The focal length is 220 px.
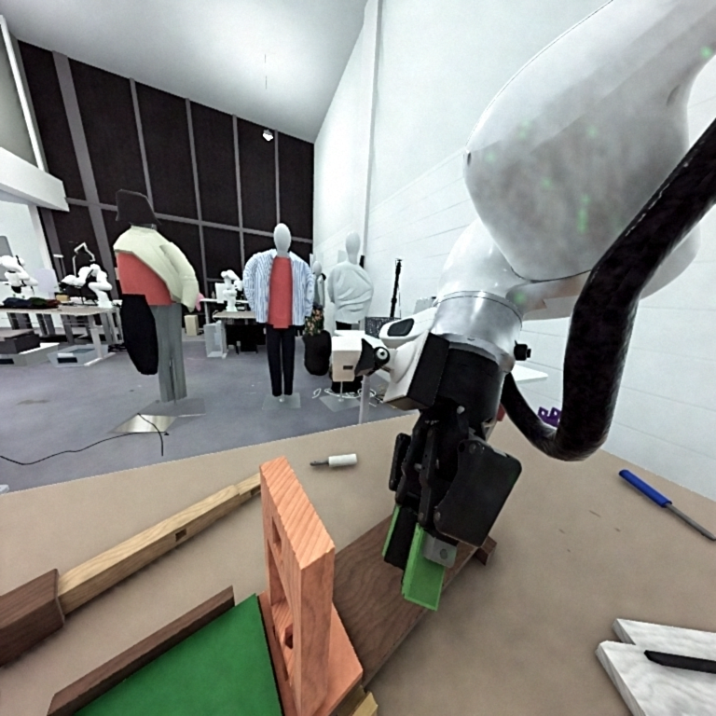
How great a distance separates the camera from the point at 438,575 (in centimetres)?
14.1

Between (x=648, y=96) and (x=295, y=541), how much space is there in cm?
24.7

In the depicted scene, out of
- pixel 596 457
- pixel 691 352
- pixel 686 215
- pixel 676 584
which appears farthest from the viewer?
pixel 691 352

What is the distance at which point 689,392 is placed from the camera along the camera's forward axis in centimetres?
97.2

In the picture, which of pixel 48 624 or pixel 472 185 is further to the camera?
pixel 48 624

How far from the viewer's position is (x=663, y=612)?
8.45 inches

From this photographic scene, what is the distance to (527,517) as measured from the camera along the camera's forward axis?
0.988 feet

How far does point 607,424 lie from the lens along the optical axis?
12.2 centimetres

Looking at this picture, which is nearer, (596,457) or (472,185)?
(472,185)

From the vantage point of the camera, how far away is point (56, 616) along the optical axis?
173 millimetres

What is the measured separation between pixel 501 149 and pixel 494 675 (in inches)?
14.36

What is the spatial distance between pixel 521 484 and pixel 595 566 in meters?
0.113

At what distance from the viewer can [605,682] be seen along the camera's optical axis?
0.561 ft

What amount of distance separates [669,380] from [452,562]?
1636mm

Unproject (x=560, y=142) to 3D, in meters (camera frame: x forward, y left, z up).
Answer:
(0.108, -0.099, 0.105)

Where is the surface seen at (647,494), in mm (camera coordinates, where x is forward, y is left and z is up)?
(345, -453, -214)

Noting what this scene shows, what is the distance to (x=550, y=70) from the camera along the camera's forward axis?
10.5cm

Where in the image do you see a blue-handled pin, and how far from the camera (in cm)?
(641,484), 35.5 cm
